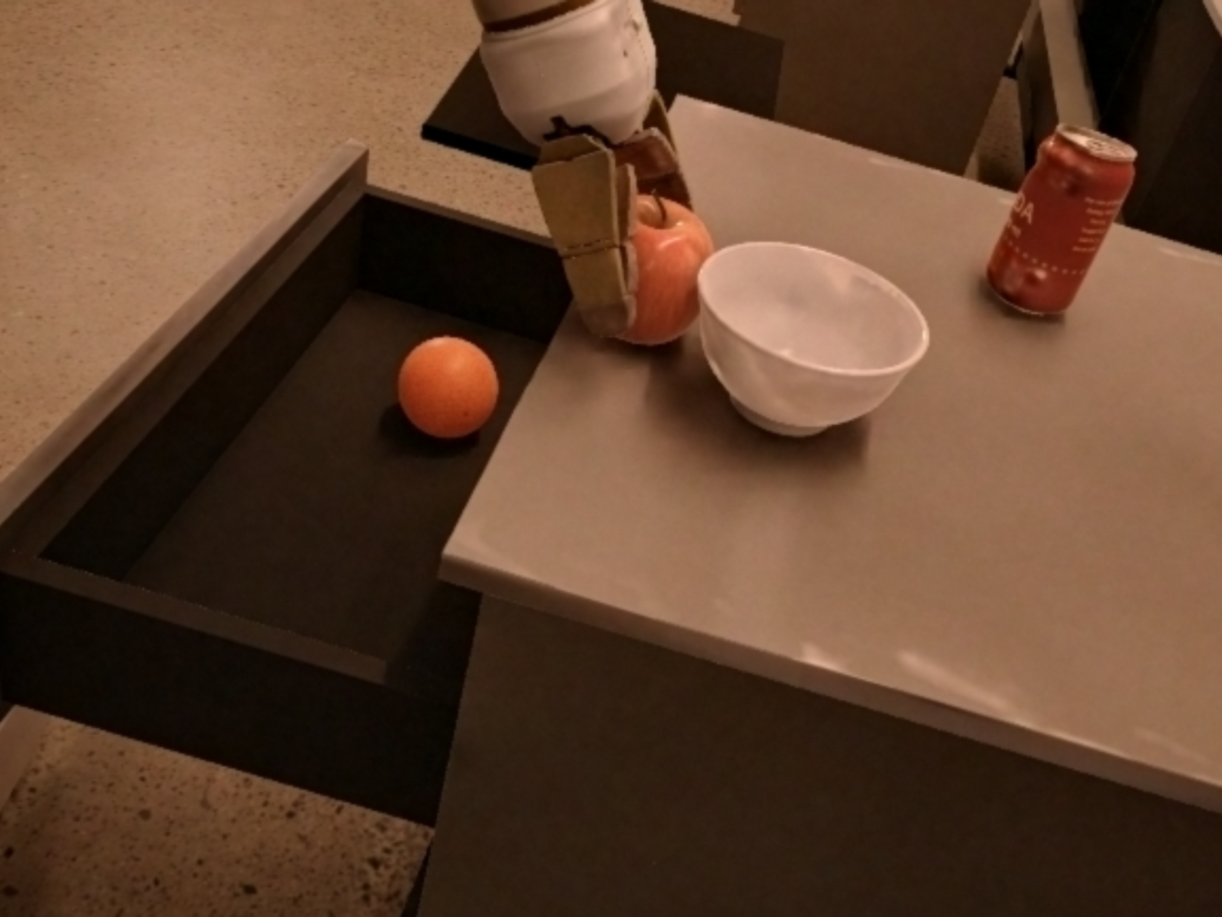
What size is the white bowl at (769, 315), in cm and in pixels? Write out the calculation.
Real size ≈ 12.3 cm
Edge pixels: (702, 339), (929, 339)
Apparent size = 929 − 702 = 227 px
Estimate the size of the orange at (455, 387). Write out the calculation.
Real size ≈ 7.4 cm
Edge pixels: (399, 387), (498, 387)
Apparent size = 498 − 399 = 99 px
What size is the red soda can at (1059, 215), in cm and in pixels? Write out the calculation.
Real size ≈ 12.8 cm
Edge pixels: (1014, 307), (1101, 133)
Apparent size = √((1101 − 1014)² + (307 − 133)²) = 195 px
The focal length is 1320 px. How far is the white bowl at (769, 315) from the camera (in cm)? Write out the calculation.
Distance from the camera = focal length × real size ÷ apparent size = 1320 × 12.3 ÷ 227 = 71.5 cm
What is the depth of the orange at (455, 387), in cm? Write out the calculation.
Distance from the camera = focal length × real size ÷ apparent size = 1320 × 7.4 ÷ 99 = 98.7 cm
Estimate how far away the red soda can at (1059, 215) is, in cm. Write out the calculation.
Distance from the camera = focal length × real size ÷ apparent size = 1320 × 12.8 ÷ 195 = 86.6 cm
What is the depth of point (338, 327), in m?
1.126
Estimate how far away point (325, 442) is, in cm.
100.5
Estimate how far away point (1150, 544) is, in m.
0.733
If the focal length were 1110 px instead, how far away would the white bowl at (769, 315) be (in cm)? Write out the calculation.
Distance from the camera = focal length × real size ÷ apparent size = 1110 × 12.3 ÷ 227 = 60.1 cm
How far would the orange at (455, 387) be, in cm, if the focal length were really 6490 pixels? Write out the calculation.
Distance from the camera = focal length × real size ÷ apparent size = 6490 × 7.4 ÷ 99 = 485.1 cm
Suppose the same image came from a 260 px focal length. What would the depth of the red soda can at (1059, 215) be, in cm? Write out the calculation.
Distance from the camera = focal length × real size ÷ apparent size = 260 × 12.8 ÷ 195 = 17.1 cm
